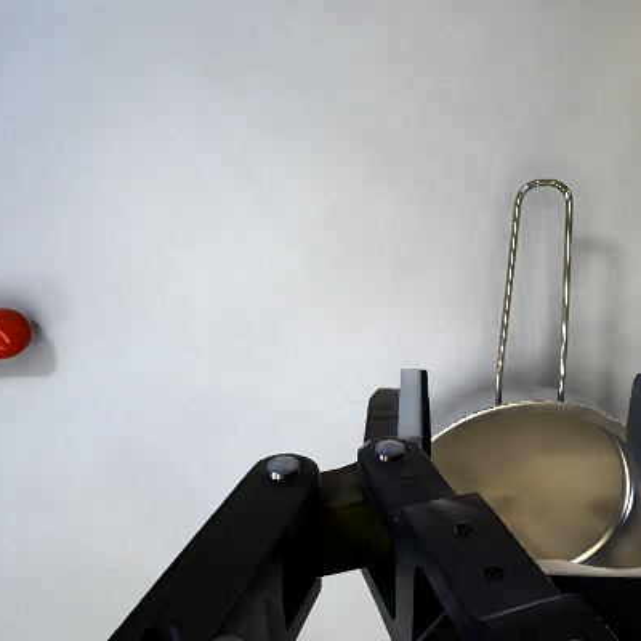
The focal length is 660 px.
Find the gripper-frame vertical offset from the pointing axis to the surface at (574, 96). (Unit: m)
Up: 0.072 m.
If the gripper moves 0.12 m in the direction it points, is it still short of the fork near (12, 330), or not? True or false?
False.
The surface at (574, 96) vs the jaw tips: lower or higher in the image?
Higher.
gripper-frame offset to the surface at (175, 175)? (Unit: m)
Left: 0.105 m, up: 0.047 m, forward: 0.068 m.
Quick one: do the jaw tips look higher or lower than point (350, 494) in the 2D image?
Higher.
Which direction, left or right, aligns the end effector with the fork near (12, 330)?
Left.
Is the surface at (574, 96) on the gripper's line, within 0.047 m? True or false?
False.
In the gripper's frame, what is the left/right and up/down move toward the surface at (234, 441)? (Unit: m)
Left: 0.094 m, down: 0.051 m.
